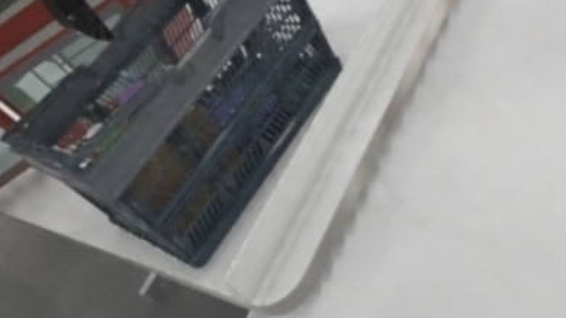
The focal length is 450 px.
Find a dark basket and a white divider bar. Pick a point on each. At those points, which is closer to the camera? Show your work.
Dark basket: at (124, 157), depth: about 36.8 cm
White divider bar: at (283, 206), depth: about 41.7 cm
Compare the depths: 36.8 < 41.7
Answer: dark basket
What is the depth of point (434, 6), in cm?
53.1
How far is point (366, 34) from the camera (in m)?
0.487
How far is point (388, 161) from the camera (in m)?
0.483
